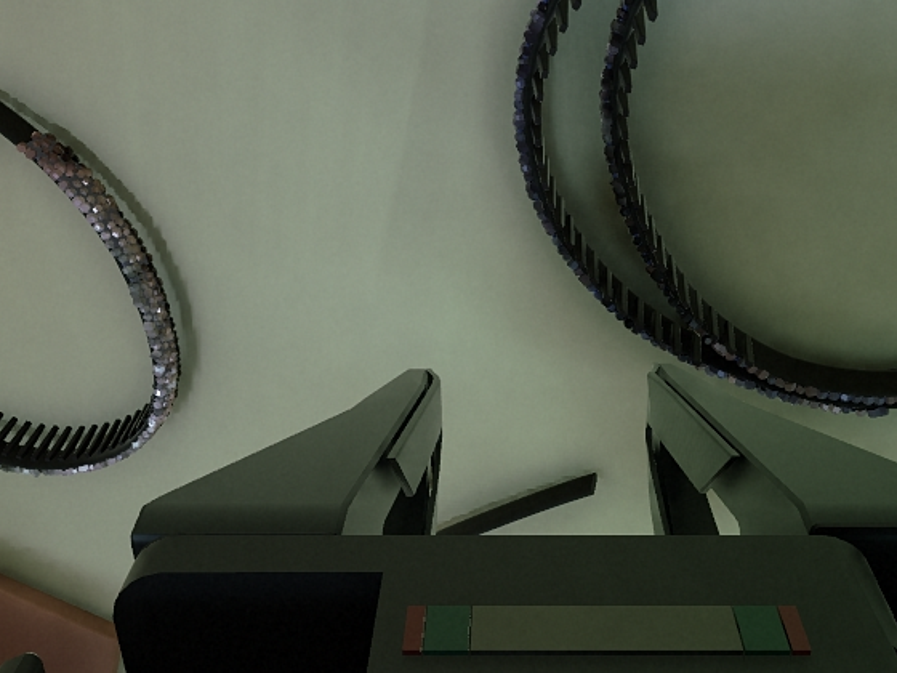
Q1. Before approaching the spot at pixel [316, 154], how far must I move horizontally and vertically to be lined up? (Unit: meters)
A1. 0.05 to the left, 0.02 up

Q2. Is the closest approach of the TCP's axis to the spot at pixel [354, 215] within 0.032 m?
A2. no

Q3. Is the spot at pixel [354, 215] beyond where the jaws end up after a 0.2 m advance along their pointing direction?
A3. no

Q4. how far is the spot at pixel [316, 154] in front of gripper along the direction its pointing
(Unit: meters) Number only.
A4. 0.08

